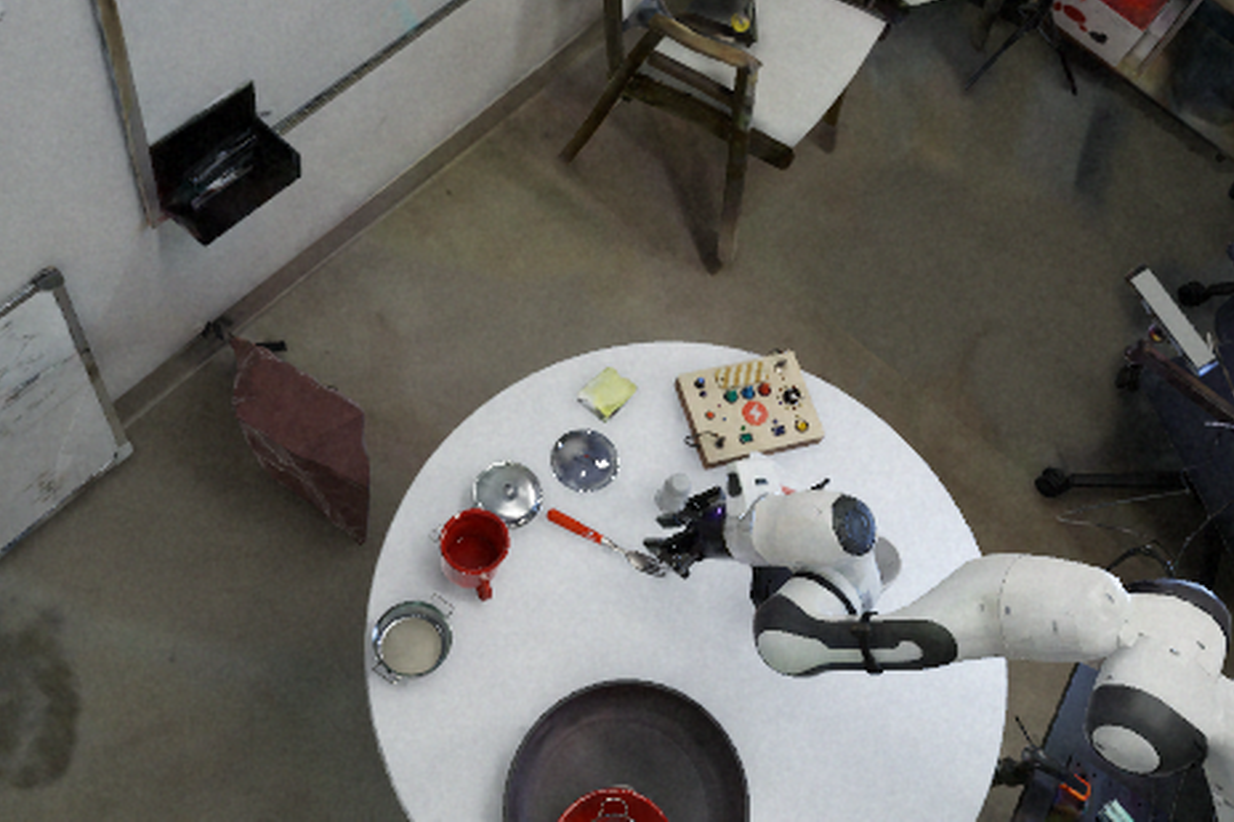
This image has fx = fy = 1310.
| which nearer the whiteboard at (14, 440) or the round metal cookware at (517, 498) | The round metal cookware. |
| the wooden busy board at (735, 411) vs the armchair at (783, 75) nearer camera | The wooden busy board. |
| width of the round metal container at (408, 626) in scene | 0.1 meters. |
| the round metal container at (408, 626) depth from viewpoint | 1.7 meters. |
